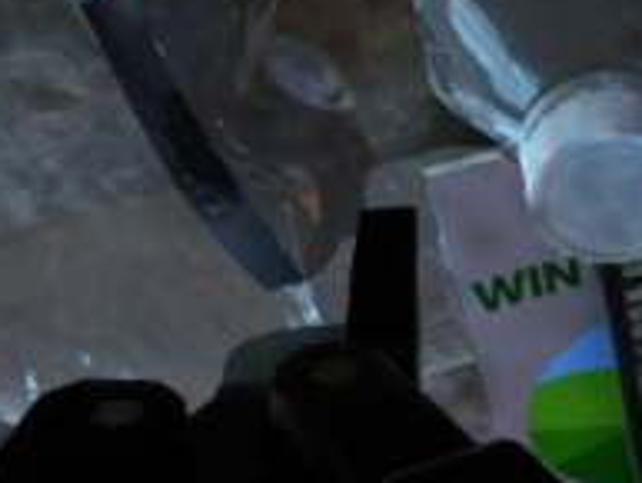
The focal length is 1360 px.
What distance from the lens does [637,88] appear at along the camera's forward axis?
0.21 m

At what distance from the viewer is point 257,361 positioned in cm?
13.5

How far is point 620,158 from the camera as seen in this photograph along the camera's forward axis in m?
0.21

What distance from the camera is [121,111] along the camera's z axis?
1.489 feet

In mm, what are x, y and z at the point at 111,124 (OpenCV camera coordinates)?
(-70, -39, 458)

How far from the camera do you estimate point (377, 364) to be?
121mm

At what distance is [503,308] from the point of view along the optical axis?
470mm

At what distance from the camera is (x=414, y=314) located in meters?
0.14

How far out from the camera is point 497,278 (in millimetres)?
459

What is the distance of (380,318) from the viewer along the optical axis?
13.5 centimetres

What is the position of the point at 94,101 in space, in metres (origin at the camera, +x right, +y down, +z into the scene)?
(-0.074, -0.046, 0.452)

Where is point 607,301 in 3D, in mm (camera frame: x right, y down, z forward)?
(94, 20, 442)
